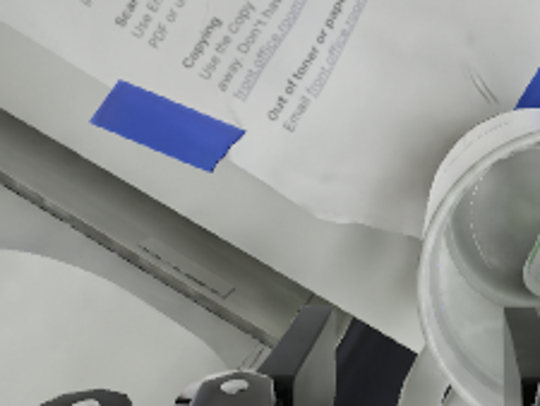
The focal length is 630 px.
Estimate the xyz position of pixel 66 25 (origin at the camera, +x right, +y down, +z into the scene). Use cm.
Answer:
(-8.7, -8.2, 31.0)

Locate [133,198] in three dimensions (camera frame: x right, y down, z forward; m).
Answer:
(-0.063, -0.005, 0.353)

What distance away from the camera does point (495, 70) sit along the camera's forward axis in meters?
0.258

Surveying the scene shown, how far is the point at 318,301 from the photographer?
34.6 centimetres

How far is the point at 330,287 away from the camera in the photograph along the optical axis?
299mm

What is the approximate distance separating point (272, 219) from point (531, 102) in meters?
0.128

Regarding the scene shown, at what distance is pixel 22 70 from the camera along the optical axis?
12.61 inches

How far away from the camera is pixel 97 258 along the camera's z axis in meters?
0.294

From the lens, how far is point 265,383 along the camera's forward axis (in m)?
0.104

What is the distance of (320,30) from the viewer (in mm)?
278

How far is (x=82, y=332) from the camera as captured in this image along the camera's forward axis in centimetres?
29.1

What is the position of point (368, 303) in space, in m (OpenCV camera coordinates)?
(0.047, 0.045, 0.295)

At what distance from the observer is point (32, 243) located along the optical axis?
0.927ft
